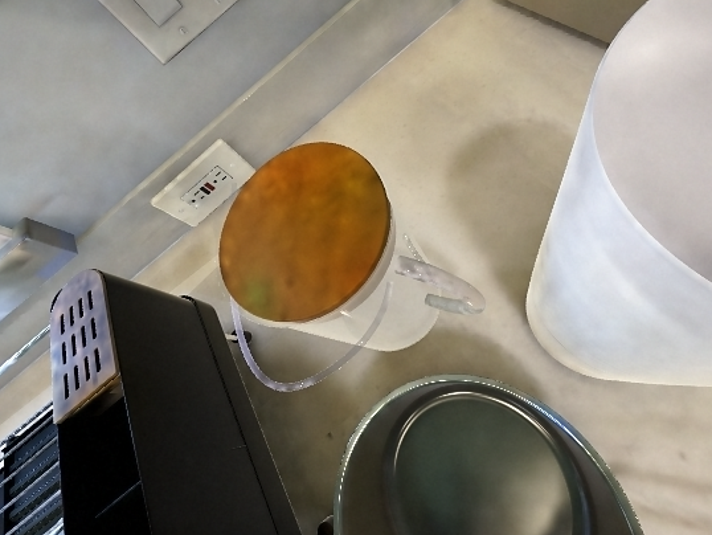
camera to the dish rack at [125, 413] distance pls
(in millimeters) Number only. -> 293
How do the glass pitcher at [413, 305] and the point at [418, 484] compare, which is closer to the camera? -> glass pitcher at [413, 305]
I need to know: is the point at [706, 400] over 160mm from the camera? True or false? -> True.
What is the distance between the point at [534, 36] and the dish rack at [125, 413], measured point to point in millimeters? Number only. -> 582
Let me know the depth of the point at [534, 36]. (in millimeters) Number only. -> 418
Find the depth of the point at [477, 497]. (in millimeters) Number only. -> 319
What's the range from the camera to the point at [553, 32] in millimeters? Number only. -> 411
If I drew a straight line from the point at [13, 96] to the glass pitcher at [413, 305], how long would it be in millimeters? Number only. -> 403
